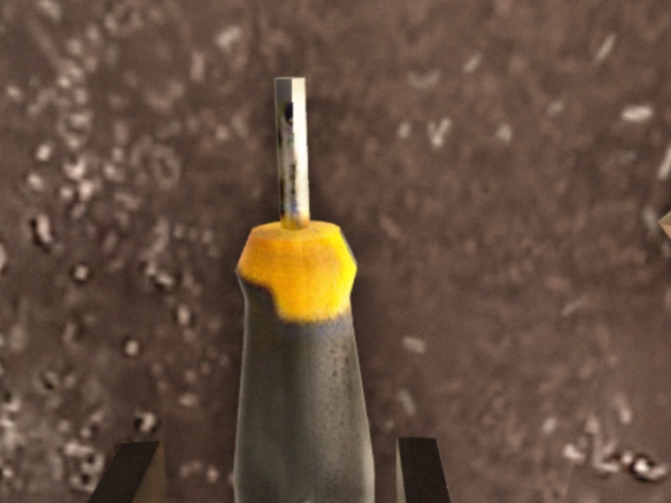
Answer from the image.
Q: How far is point column 349, row 478 from me, looking through this camera in metres? Number only.
A: 0.162
Q: What distance separates point column 109, row 469 from point column 271, row 358 in metres? Number only.
A: 0.032
Q: Need depth of point column 109, row 469 from the camera. Give it in metres. Number only.
A: 0.147
Q: what depth is point column 299, row 470 at
Give it in metres. Number only.
A: 0.158
Q: i need the depth for point column 344, row 376
Give it in metres. Number only.
A: 0.160
Q: Give an estimate of the distance between point column 300, row 99 and point column 344, row 376. Give it in metres. Number only.
A: 0.049
